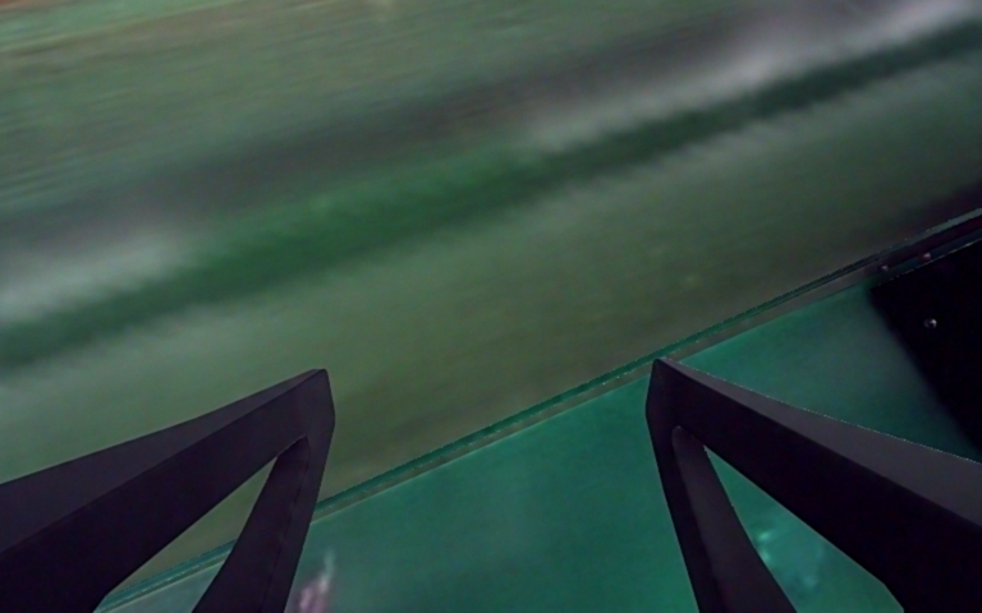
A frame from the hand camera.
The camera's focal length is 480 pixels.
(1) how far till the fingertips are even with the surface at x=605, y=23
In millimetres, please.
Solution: About 224 millimetres, forward only.
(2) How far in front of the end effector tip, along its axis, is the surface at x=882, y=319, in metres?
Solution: The surface at x=882, y=319: 0.108 metres.
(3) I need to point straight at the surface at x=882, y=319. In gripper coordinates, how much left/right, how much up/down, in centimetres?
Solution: You'd move 17.7 centimetres right and 4.1 centimetres down.
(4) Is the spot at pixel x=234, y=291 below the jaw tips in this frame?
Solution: Nope.
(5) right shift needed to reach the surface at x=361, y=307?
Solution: Nope.
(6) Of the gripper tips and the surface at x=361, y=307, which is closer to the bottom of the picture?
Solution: The gripper tips are nearer the bottom of the picture than the surface at x=361, y=307.
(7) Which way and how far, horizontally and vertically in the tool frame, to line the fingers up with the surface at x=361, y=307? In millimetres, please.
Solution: The gripper should go 54 millimetres left and 28 millimetres down.
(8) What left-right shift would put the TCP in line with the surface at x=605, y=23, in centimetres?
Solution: It comes to 6.4 centimetres right.
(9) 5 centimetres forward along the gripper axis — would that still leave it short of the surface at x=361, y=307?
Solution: Yep.
